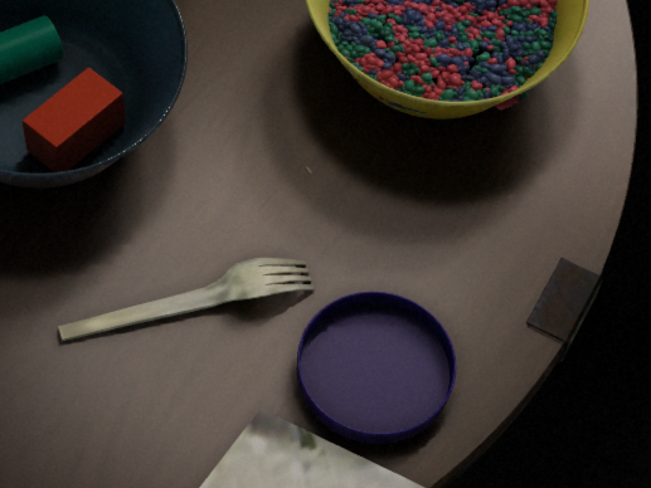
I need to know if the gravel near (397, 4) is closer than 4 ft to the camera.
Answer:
no
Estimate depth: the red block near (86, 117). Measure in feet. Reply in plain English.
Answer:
About 5.1 ft.
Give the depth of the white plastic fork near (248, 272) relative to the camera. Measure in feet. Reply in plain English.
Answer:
Somewhere near 5.1 ft.
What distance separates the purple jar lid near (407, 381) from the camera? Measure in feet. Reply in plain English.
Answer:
The depth is 5.0 ft.
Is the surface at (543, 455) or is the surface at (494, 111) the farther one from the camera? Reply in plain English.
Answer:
Looks like the surface at (543, 455).
